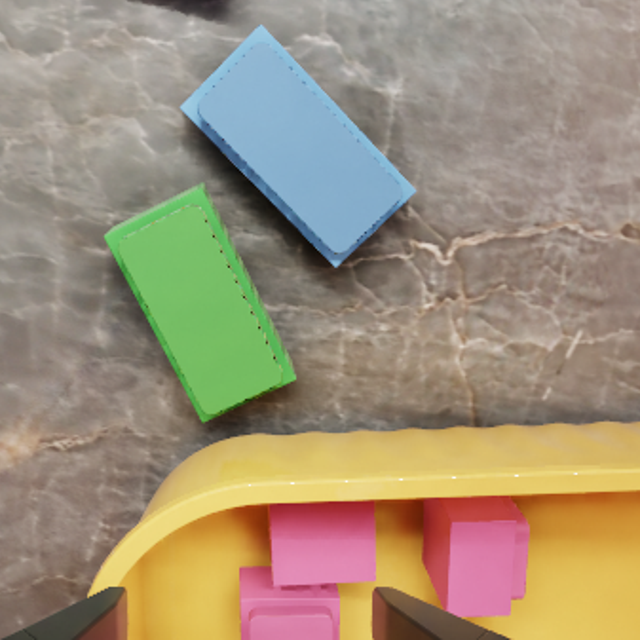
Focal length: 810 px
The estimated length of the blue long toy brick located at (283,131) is 63 mm.
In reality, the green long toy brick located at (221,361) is 33 mm wide.
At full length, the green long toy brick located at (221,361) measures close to 63 mm.
